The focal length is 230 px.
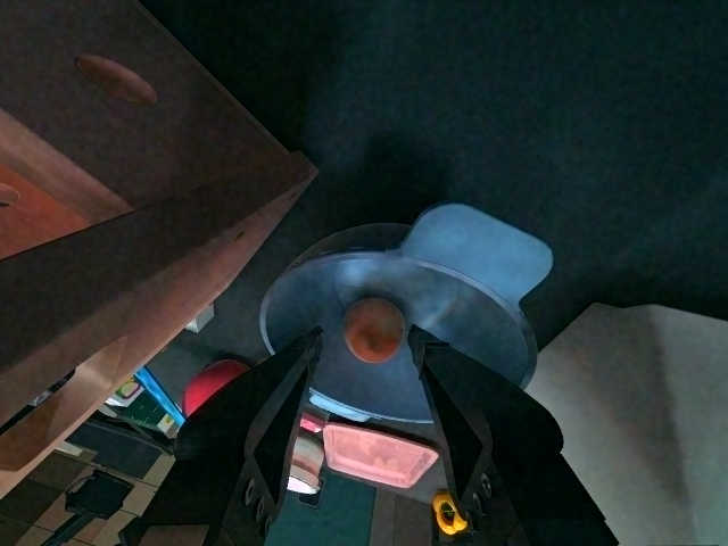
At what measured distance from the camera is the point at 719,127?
7.7 centimetres

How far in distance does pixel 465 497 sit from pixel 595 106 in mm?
143

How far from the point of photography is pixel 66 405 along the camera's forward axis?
0.283 feet

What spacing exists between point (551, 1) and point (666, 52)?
1.54 inches

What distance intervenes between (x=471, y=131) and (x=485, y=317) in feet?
0.29

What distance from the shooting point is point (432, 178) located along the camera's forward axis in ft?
0.34

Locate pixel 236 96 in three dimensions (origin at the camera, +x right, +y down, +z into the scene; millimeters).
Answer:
(-56, -78, 100)

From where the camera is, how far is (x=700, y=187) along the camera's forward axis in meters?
0.09

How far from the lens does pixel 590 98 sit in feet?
0.26

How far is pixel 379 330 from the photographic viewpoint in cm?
13.0

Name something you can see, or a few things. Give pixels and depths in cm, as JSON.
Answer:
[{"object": "long blue toy", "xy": [160, 398], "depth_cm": 20.6}, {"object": "pink rectangular slab", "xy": [353, 443], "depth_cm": 33.5}]

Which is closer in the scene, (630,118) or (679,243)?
(630,118)

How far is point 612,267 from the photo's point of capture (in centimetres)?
11.2

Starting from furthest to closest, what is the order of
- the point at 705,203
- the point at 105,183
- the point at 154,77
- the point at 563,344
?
1. the point at 563,344
2. the point at 705,203
3. the point at 154,77
4. the point at 105,183

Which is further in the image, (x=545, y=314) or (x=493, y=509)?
(x=545, y=314)

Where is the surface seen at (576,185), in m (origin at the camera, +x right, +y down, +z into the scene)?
(0.089, -0.036, 0.095)

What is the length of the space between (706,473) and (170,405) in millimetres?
320

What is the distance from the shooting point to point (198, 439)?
6.1 centimetres
